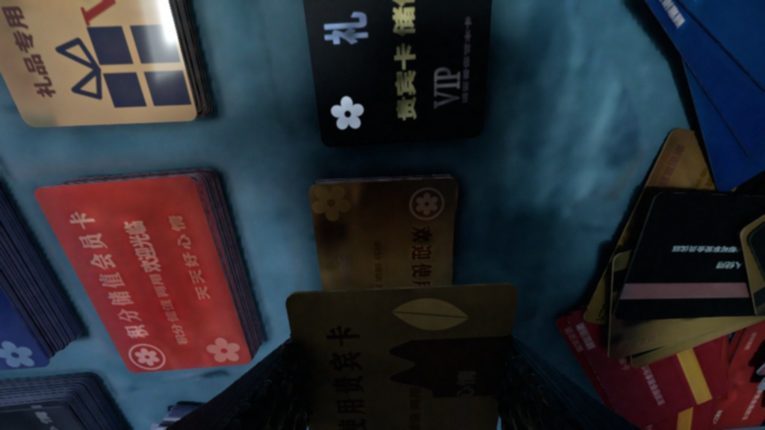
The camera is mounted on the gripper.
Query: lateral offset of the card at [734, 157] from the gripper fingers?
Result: Right 5 in
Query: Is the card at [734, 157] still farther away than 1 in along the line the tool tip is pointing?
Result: Yes
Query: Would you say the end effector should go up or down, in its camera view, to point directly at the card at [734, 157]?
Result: Up
